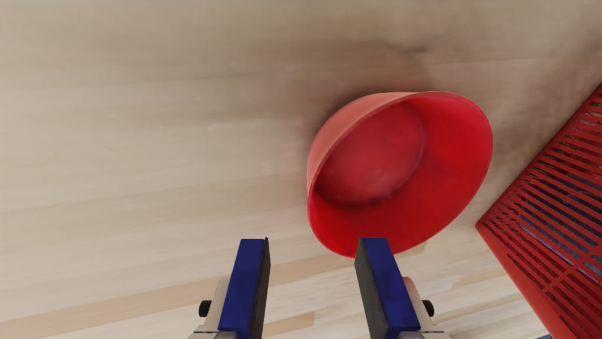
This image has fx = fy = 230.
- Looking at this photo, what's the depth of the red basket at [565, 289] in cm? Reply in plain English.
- From where the picture was taken, the red basket at [565, 289] is about 17.7 cm away.
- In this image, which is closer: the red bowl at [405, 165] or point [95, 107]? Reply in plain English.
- Of the red bowl at [405, 165] and point [95, 107], the shallower in depth is point [95, 107].
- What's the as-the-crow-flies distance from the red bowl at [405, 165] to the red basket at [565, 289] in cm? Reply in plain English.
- The segment joining the red bowl at [405, 165] and the red basket at [565, 289] has a length of 15.1 cm.
